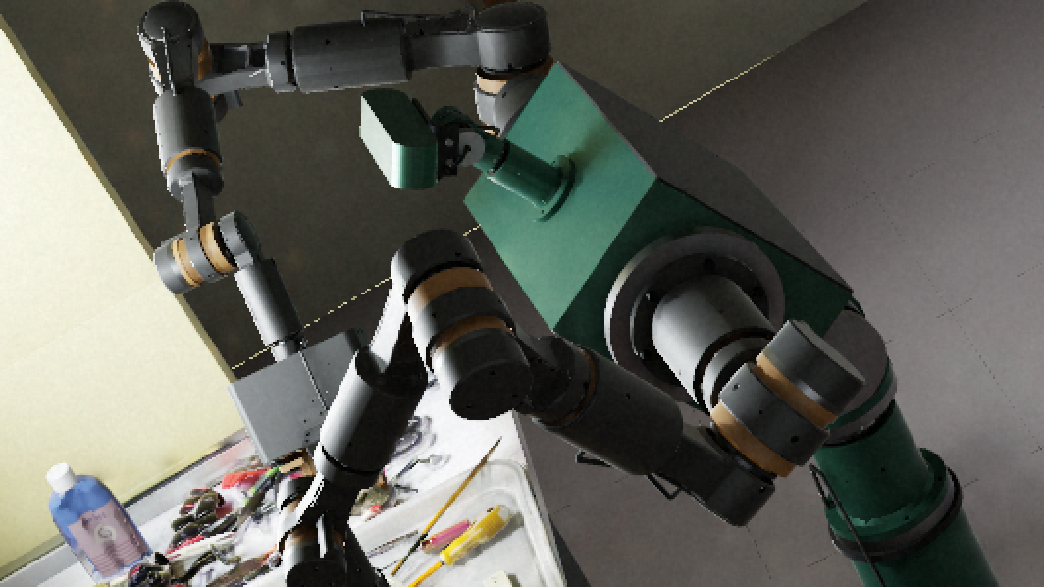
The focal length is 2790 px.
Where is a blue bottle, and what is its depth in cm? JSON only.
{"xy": [116, 546], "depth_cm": 316.0}
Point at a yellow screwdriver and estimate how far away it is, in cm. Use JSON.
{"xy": [485, 523], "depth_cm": 294.0}
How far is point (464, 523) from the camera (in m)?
2.970
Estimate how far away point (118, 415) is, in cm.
325.7
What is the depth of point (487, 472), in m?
3.024
